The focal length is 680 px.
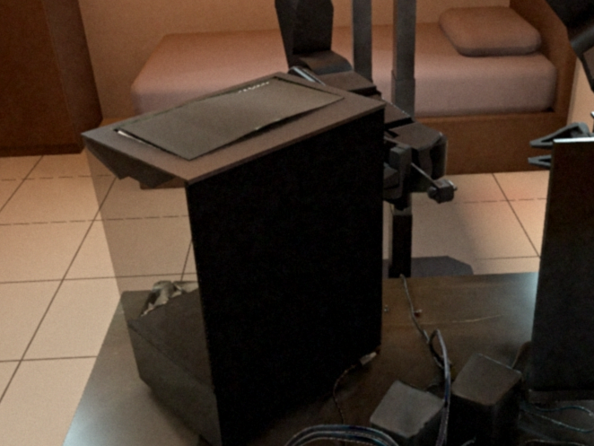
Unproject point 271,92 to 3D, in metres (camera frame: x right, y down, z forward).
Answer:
(-0.032, -0.167, 0.883)

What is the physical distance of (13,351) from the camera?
2265mm

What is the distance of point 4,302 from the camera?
2.50 metres

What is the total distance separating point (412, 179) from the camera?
98.9cm

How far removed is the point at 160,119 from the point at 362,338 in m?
0.41

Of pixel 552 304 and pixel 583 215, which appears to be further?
pixel 552 304

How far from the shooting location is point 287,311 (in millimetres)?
838

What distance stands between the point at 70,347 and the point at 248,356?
5.299ft

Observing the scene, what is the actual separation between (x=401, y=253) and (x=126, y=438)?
38.89 inches

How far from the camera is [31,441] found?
1922 millimetres

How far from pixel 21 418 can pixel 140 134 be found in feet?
5.01

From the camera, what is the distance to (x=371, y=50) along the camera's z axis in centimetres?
148.2

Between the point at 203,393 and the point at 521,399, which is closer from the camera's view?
the point at 203,393

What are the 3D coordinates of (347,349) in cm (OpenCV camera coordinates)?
(7.1, 17.7, 95.5)

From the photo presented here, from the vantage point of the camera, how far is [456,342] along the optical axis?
102.8 centimetres

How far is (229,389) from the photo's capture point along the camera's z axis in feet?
2.67

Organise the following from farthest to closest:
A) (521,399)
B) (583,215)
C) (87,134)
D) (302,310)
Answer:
(521,399) > (302,310) > (87,134) > (583,215)

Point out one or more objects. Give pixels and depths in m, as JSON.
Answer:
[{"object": "black pc tower", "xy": [214, 240], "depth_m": 0.720}, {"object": "black cable", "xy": [448, 366], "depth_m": 0.749}, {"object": "dark grey panel", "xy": [184, 124], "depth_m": 0.787}]
